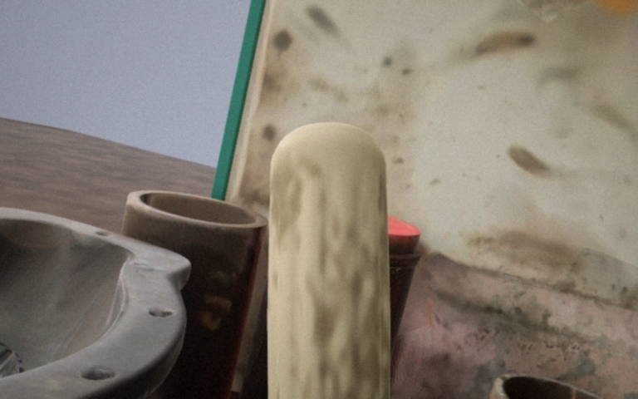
Question: Give me the range from the camera to the surface at (418, 253). [centimetres] Answer in a sentence.
Answer: That's 49.6 centimetres.

Question: what is distance between the surface at (57, 237) and the surface at (78, 272)
[centimetres] Tell me briefly.
Answer: Roughly 3.3 centimetres in a straight line.

Question: Between the surface at (520, 382) and the surface at (386, 396), what's the distance (centimetres)? Tell me briefly.
Answer: 40.4 centimetres or so.

